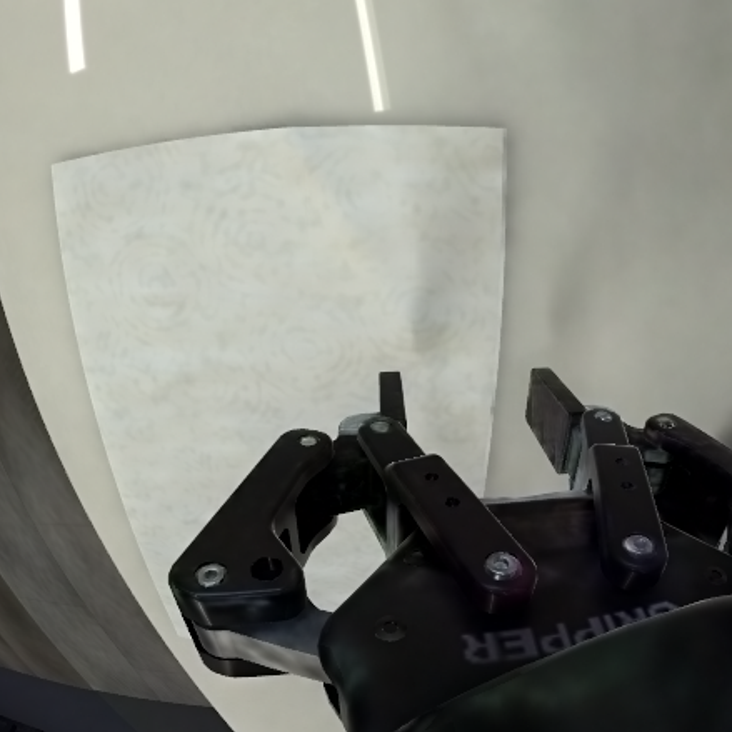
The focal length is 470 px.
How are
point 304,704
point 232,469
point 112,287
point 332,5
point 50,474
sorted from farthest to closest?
point 50,474, point 304,704, point 232,469, point 112,287, point 332,5

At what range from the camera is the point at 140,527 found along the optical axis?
0.732 feet

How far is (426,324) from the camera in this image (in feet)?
0.593

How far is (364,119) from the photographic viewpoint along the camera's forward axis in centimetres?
15.5

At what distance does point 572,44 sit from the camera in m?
0.141

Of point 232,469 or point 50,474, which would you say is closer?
point 232,469

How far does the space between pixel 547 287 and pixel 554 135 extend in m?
0.061

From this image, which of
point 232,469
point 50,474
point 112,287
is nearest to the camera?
point 112,287

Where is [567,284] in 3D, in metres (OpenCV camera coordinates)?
(0.082, -0.033, 0.179)

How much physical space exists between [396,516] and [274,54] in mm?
159

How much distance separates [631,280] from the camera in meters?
0.178

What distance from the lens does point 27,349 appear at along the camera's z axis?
18.7 cm

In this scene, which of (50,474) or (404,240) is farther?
(50,474)

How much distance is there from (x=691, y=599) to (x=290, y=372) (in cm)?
15.9

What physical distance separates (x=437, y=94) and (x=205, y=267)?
0.110 metres

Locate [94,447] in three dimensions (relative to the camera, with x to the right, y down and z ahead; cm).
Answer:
(-13.6, 4.2, 20.8)

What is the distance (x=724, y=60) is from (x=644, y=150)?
71 millimetres

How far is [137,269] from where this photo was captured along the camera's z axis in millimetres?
172

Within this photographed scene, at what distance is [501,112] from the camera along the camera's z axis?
0.153 metres

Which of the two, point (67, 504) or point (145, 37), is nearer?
point (145, 37)

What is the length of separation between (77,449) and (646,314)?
281 millimetres

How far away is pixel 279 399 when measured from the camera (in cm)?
19.4

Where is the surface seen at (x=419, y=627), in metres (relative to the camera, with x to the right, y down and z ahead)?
(0.008, 0.040, 0.065)
